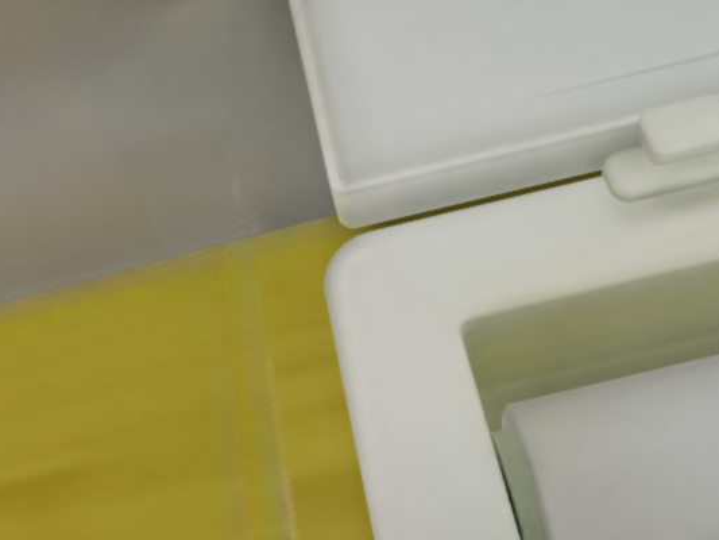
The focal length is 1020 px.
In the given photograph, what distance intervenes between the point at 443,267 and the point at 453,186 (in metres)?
0.016

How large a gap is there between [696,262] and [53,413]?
157 millimetres

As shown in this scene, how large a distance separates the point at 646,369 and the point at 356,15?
0.086m

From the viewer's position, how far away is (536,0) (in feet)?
0.638

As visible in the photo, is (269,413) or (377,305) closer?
(377,305)

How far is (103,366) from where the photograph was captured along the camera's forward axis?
24.9 cm

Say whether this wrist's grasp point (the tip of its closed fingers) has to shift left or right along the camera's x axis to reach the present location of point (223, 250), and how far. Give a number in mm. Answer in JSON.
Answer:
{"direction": "left", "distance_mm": 34}

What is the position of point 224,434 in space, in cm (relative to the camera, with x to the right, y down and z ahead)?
(-3.1, 3.8, 23.4)

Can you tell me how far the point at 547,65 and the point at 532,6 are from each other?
0.015 m

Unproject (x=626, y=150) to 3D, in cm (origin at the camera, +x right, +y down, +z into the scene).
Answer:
(4.3, -1.9, 16.5)

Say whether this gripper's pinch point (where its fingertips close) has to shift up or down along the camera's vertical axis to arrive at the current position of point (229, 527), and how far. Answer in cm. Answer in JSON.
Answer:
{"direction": "down", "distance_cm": 2.2}

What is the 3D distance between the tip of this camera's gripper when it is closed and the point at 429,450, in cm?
3.1

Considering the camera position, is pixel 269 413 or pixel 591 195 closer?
pixel 591 195

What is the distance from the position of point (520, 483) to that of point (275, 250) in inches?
4.95

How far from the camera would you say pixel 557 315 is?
0.158 metres

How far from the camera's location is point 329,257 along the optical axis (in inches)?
10.17

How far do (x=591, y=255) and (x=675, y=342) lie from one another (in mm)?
27

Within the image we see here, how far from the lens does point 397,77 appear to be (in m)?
0.189

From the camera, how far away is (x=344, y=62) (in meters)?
0.193

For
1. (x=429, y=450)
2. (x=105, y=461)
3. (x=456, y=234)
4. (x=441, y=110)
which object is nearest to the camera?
(x=429, y=450)

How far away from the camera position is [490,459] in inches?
5.52

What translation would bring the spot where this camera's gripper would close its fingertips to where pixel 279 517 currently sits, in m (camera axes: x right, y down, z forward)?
(-0.016, 0.020, 0.106)

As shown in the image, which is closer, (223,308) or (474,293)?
(474,293)

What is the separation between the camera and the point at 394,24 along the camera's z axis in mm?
196

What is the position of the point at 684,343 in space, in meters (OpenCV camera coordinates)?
(0.055, 0.012, 0.173)

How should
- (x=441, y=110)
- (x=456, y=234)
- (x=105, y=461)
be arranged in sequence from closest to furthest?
(x=456, y=234)
(x=441, y=110)
(x=105, y=461)

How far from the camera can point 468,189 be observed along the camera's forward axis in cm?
17.0
